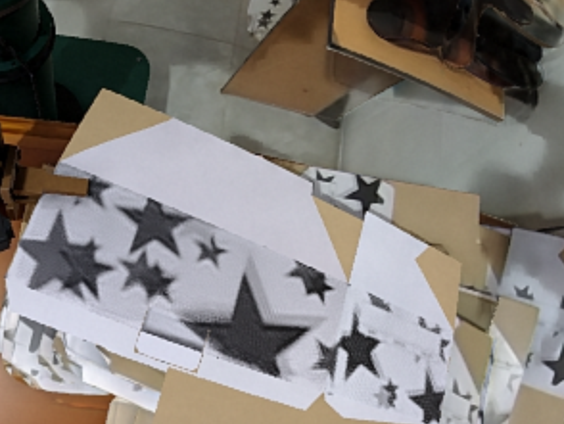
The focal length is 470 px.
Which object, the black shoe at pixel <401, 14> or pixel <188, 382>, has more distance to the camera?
the black shoe at pixel <401, 14>
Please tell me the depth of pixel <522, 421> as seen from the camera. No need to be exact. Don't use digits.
fifty-three centimetres
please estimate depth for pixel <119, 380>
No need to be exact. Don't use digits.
forty-one centimetres
